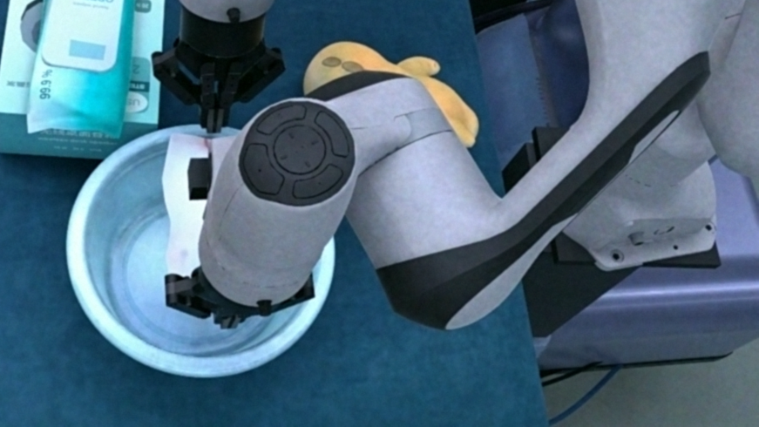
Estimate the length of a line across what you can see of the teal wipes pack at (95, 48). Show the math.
True size ≈ 9.5 cm
Edges: (37, 45), (132, 51)
Size in pixels = √((132 - 37)² + (51 - 45)²) = 95 px
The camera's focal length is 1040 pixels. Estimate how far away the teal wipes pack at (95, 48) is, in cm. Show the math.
Distance = focal length × true size / size in pixels = 1040 × 9.5 / 95 = 104.0 cm
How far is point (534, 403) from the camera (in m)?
1.089
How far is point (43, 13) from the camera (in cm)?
108.1
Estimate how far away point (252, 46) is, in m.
0.921
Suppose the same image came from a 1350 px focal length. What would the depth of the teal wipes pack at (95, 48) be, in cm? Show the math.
Distance = focal length × true size / size in pixels = 1350 × 9.5 / 95 = 135.0 cm
